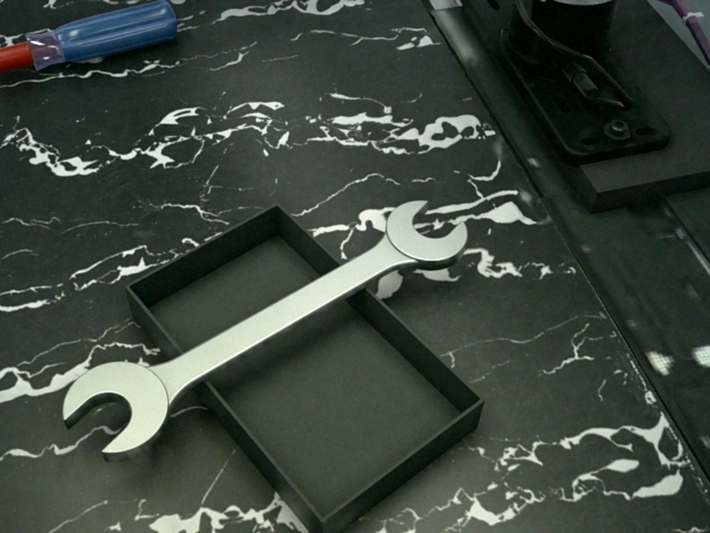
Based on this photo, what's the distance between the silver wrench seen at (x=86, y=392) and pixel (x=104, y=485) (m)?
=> Roughly 0.044 metres.
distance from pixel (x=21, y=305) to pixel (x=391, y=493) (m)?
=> Approximately 0.218 metres.
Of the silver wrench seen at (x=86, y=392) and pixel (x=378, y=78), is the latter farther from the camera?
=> Yep
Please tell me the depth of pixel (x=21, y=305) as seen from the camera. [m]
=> Estimated at 0.465 metres.
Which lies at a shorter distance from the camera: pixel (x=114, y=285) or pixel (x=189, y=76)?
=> Should be pixel (x=114, y=285).
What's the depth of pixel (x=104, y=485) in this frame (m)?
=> Approximately 0.401 metres.
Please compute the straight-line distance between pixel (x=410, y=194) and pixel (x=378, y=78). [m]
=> About 0.111 metres, straight-line.
